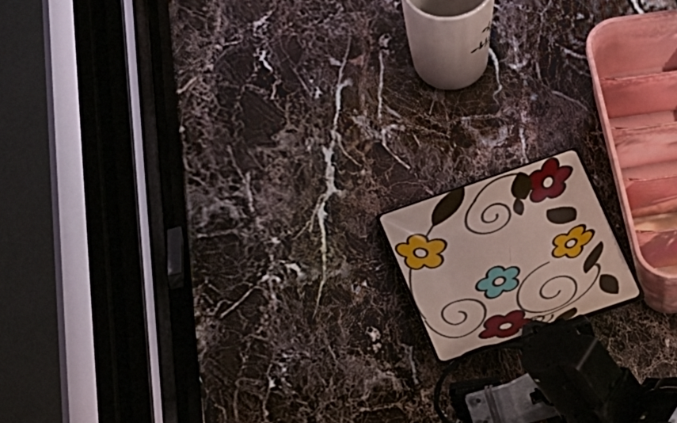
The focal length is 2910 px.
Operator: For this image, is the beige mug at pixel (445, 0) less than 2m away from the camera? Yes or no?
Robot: No.
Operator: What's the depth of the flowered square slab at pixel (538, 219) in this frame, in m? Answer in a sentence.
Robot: From where the picture was taken, the flowered square slab at pixel (538, 219) is about 2.80m away.
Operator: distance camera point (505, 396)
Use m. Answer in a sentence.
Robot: Relative to the camera, point (505, 396) sits at a depth of 2.62m.
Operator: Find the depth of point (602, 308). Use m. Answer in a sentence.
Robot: The scene depth at point (602, 308) is 2.70m.
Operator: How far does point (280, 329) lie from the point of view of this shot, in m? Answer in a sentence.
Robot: The scene depth at point (280, 329) is 2.79m.
